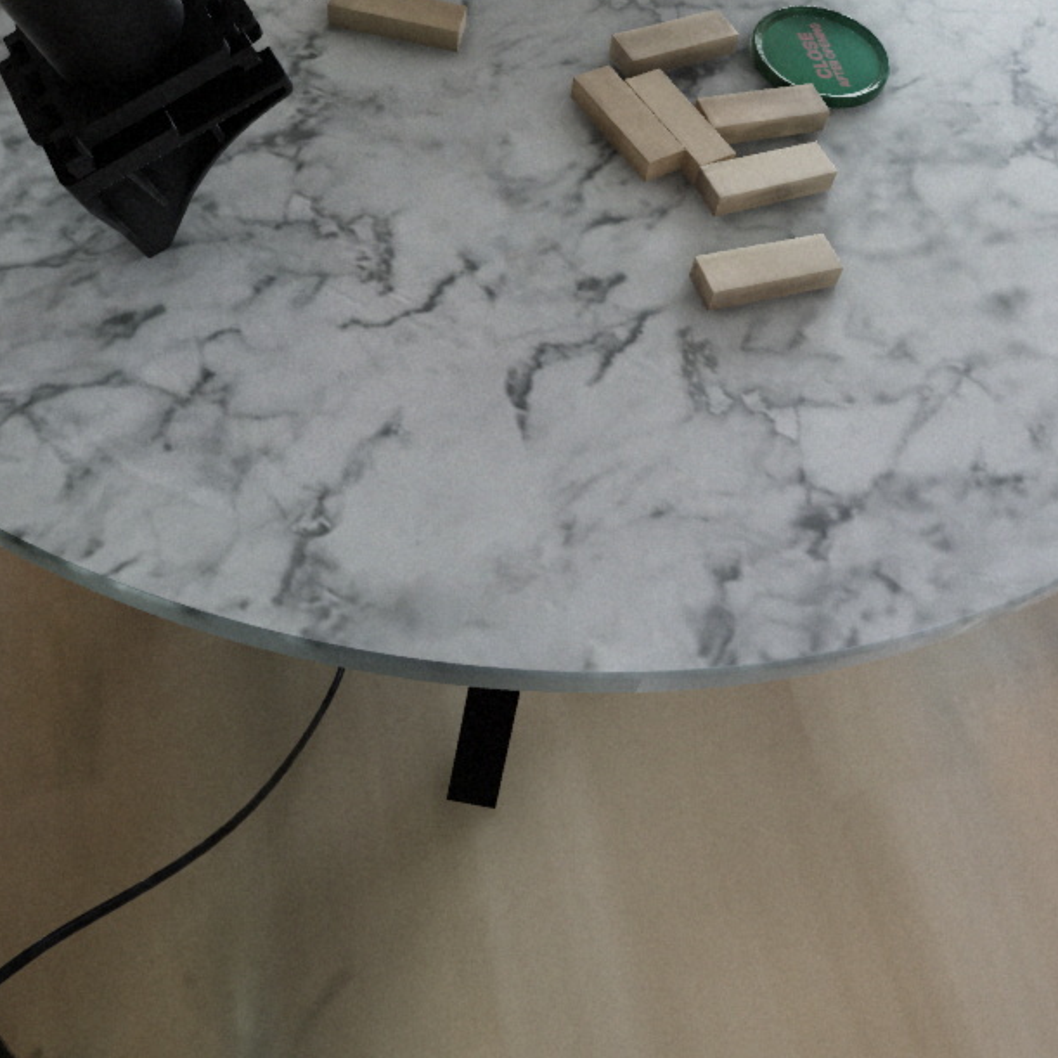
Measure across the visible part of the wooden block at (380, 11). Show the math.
True size ≈ 7.7 cm
Edge pixels: (329, 1), (463, 29)
Apparent size = √((463 − 329)² + (29 − 1)²) = 137 px
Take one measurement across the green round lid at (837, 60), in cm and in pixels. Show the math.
True size ≈ 8.7 cm
Edge pixels: (753, 31), (888, 78)
Apparent size = √((888 − 753)² + (78 − 31)²) = 143 px
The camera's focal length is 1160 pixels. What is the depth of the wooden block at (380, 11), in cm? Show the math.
Distance from the camera = focal length × true size ÷ apparent size = 1160 × 7.7 ÷ 137 = 65.2 cm
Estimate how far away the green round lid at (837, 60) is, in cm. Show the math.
Distance from the camera = focal length × true size ÷ apparent size = 1160 × 8.7 ÷ 143 = 70.6 cm
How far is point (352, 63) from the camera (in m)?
0.65
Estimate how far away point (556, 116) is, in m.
0.65
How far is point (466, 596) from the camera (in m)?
0.48
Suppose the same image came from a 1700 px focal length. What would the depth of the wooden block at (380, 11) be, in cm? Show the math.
Distance from the camera = focal length × true size ÷ apparent size = 1700 × 7.7 ÷ 137 = 95.5 cm
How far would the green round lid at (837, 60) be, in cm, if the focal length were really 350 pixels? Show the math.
Distance from the camera = focal length × true size ÷ apparent size = 350 × 8.7 ÷ 143 = 21.3 cm
